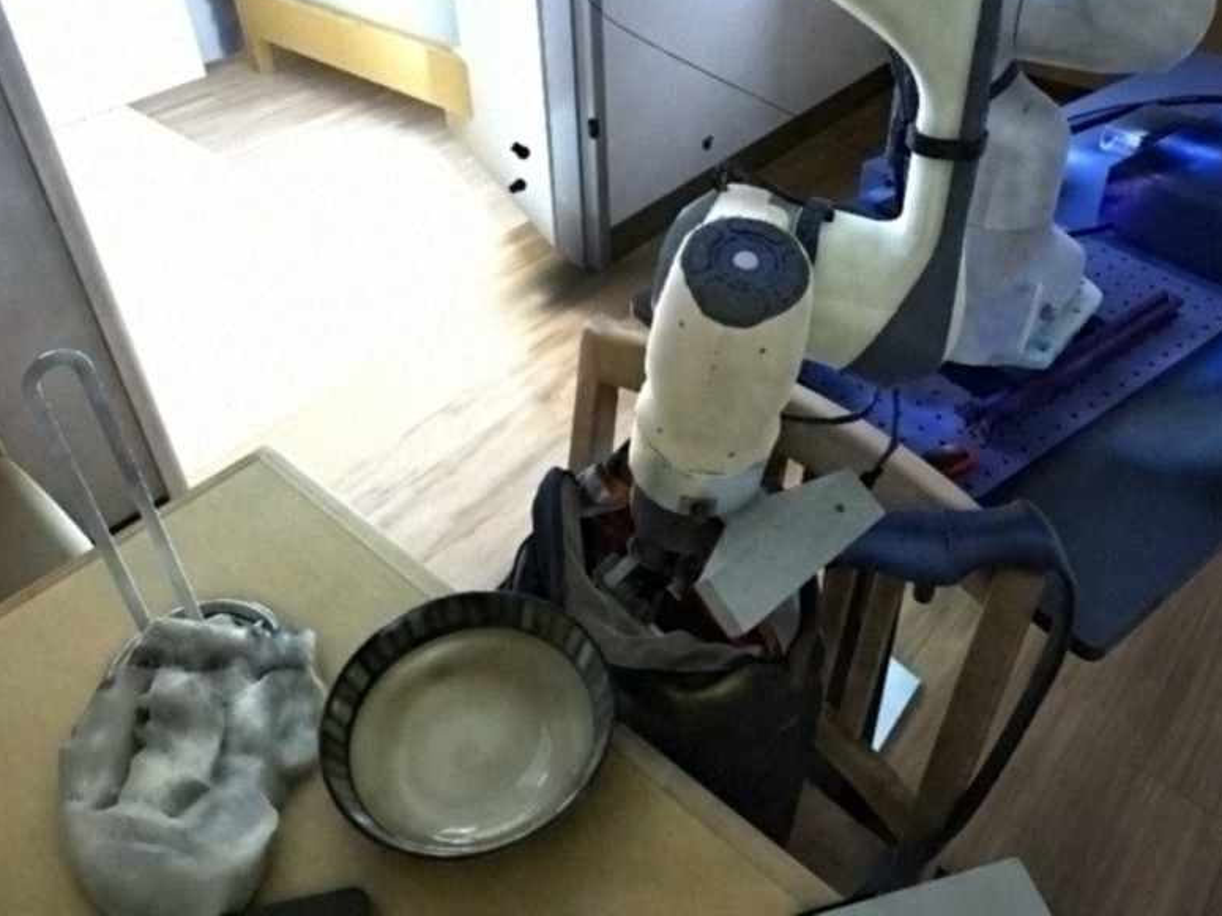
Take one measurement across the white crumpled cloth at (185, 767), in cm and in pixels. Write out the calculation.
Actual size ≈ 14.9 cm
Edges: (61, 747), (289, 784)
Apparent size = √((289 − 61)² + (784 − 747)²) = 231 px
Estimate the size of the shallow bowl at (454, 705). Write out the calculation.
Actual size ≈ 19.8 cm
Edges: (329, 794), (605, 657)
Apparent size = √((605 − 329)² + (794 − 657)²) = 308 px
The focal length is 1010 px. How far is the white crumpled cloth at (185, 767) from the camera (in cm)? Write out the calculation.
Distance = focal length × actual size ÷ apparent size = 1010 × 14.9 ÷ 231 = 65.1 cm
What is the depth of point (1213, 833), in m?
1.41
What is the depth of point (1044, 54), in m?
0.79
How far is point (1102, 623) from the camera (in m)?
0.78
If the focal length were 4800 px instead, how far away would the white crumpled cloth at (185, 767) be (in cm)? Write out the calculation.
Distance = focal length × actual size ÷ apparent size = 4800 × 14.9 ÷ 231 = 309.6 cm
